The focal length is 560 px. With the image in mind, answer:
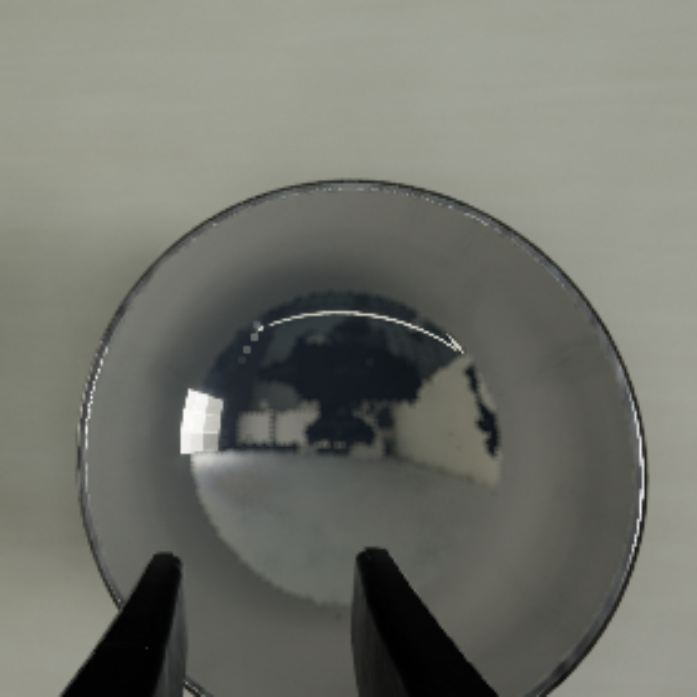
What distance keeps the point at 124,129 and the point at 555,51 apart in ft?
0.589

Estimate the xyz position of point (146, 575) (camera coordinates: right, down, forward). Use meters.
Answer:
(-0.034, 0.037, 0.090)

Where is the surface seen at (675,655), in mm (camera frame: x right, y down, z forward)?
(102, 99, 212)

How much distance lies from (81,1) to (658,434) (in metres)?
0.296

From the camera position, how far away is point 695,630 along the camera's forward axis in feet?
0.699

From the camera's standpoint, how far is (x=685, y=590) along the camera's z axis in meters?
0.215

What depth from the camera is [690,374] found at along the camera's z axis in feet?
0.735

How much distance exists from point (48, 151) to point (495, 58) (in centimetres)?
19.2

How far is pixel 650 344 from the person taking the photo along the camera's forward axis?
22.5 cm

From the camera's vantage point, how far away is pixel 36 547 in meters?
0.205

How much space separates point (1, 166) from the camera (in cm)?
22.3

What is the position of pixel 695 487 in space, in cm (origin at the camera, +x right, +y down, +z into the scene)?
(11.3, 4.6, 21.9)

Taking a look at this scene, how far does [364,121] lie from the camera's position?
23.2 cm

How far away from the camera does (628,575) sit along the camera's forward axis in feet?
0.476

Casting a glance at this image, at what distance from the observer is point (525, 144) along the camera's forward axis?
233 millimetres
